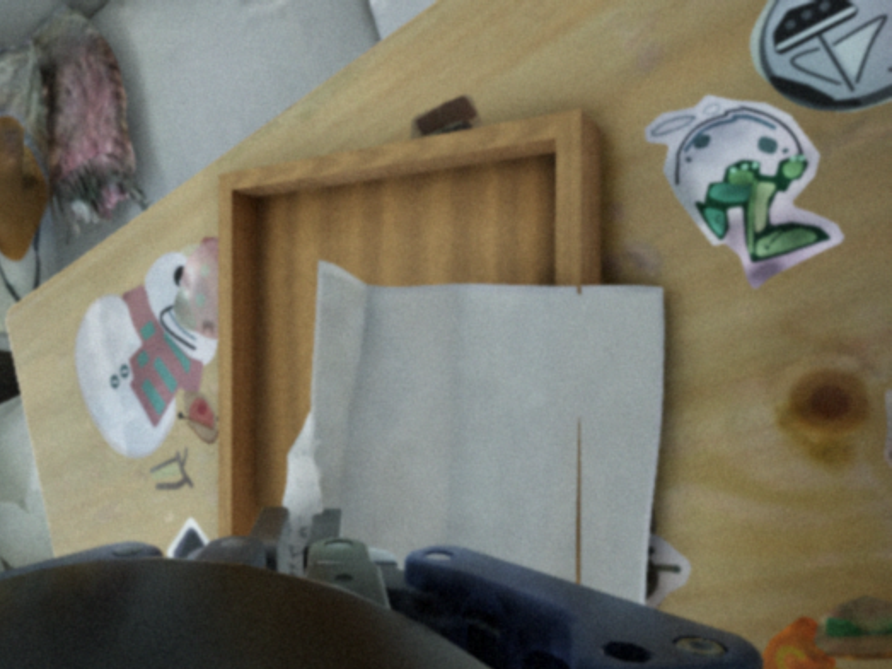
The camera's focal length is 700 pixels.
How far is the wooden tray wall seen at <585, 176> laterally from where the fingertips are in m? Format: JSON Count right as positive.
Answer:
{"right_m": 0.090}
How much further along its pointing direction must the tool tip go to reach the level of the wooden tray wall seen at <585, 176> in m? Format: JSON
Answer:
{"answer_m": 0.052}
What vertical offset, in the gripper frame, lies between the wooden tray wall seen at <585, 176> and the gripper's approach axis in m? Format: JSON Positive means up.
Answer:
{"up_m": 0.106}
